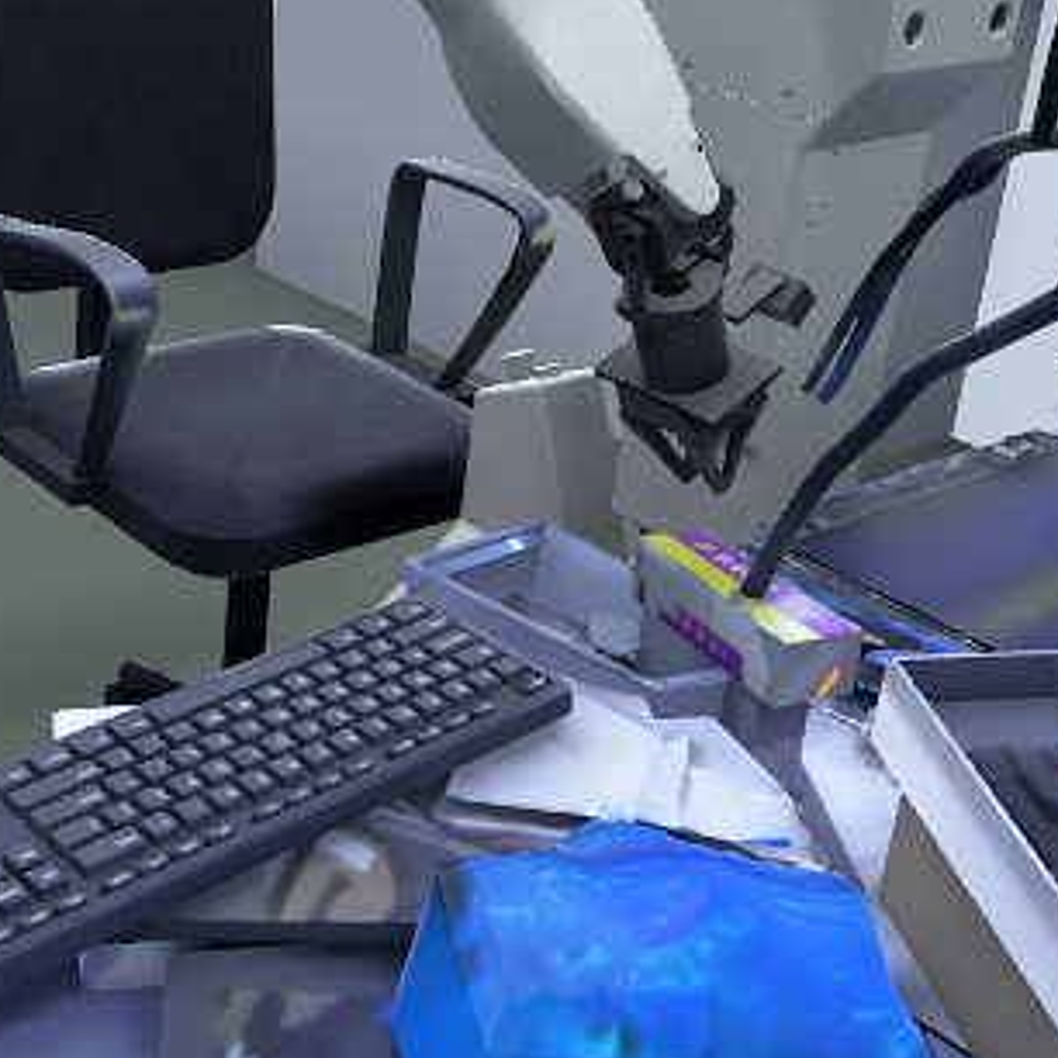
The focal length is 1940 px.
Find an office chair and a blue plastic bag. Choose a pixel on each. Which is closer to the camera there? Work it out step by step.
Office chair: at (157, 60), depth ~ 228.2 cm
Blue plastic bag: at (731, 962), depth ~ 86.1 cm
Depths: 86.1 < 228.2
Closer: blue plastic bag
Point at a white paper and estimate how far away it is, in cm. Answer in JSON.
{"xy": [575, 752], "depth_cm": 102.6}
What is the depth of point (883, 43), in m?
1.495
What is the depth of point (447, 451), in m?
2.091
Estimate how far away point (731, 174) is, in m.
1.630
